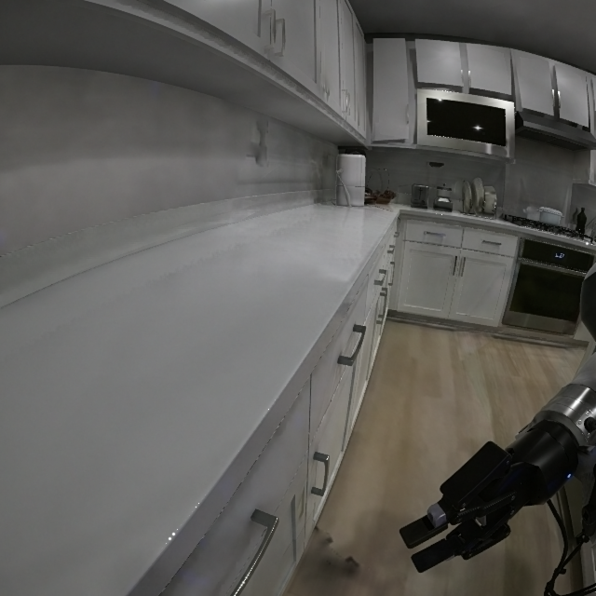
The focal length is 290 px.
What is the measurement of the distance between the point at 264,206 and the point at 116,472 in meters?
1.413

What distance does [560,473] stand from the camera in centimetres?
14.3

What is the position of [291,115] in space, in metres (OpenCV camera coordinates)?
(-0.032, -0.955, 1.318)

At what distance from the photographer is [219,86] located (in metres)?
0.806

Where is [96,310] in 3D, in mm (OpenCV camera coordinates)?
(-326, 20, 394)

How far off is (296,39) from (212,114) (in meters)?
0.432

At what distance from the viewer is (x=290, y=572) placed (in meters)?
0.570

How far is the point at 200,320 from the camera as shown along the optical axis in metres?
0.371

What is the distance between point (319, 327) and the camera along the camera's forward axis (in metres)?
0.356

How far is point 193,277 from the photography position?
53.3 centimetres

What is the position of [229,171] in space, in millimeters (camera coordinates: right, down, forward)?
(-289, -533, 1132)

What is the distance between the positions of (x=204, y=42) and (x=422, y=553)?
0.879 metres

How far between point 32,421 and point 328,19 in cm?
176.5

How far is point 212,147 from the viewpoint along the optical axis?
99.8 centimetres

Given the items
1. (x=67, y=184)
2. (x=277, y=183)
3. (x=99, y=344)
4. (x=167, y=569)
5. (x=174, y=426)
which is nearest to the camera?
(x=167, y=569)

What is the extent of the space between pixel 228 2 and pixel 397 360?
78.25 inches

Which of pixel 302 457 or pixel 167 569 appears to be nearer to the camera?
pixel 167 569

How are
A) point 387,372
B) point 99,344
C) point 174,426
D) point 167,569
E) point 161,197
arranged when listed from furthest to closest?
point 387,372 → point 161,197 → point 99,344 → point 174,426 → point 167,569

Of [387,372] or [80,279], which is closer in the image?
[80,279]

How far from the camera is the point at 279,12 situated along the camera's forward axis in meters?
0.619

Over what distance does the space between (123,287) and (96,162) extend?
391 millimetres

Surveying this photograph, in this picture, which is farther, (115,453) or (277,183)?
(277,183)

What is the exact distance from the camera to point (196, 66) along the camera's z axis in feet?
1.999
